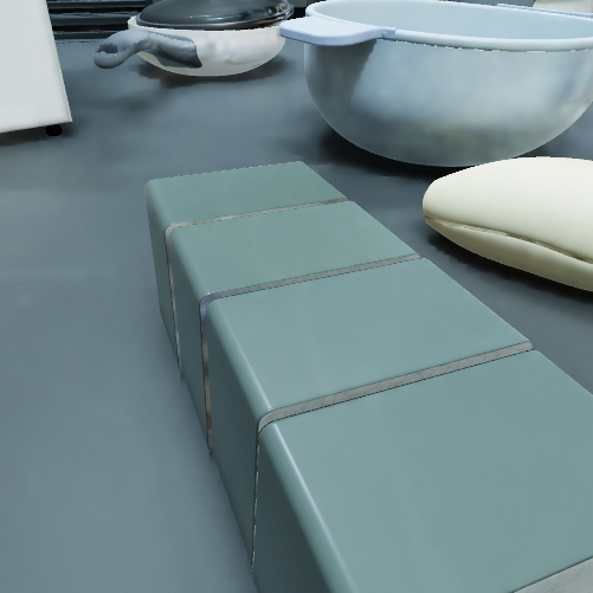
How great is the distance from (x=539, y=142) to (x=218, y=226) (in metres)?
0.164

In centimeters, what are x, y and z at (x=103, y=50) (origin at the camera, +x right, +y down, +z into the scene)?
(-10.3, -12.9, 24.1)

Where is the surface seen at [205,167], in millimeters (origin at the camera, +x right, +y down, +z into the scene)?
(-41, -55, 203)

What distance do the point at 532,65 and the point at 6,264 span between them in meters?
0.179

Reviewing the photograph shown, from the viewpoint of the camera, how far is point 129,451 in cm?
8.5

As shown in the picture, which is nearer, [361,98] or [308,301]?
[308,301]

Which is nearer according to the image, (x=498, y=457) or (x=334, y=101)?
(x=498, y=457)

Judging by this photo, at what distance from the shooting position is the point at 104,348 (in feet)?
0.352

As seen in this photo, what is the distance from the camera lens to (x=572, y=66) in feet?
0.567

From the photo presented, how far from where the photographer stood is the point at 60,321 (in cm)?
11.4

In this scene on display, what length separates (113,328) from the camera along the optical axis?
0.113 meters

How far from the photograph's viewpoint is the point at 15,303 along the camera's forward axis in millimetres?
118

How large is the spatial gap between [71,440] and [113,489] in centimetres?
1.5

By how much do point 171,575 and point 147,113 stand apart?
0.837 ft

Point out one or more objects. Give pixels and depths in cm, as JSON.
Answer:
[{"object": "lidded frying pan", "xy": [158, 45], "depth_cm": 27.7}, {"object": "banana", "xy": [569, 226], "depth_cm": 12.7}, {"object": "round container", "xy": [491, 64], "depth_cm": 16.6}, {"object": "glass lid", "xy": [238, 12], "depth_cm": 31.1}]

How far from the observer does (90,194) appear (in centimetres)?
17.4

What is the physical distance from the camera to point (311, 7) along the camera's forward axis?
0.208 metres
